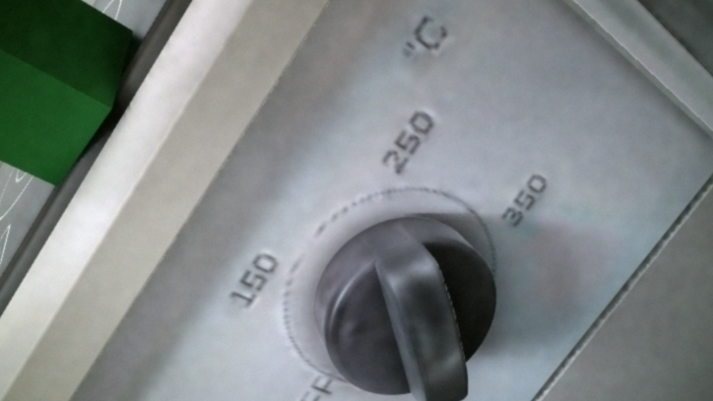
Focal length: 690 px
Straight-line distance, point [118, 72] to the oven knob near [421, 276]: 3.4 inches.
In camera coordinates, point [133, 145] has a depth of 5.2 inches.
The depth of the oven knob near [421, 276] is 5.3 inches.
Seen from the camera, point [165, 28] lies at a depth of 6.0 inches.
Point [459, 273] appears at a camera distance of 5.8 inches.
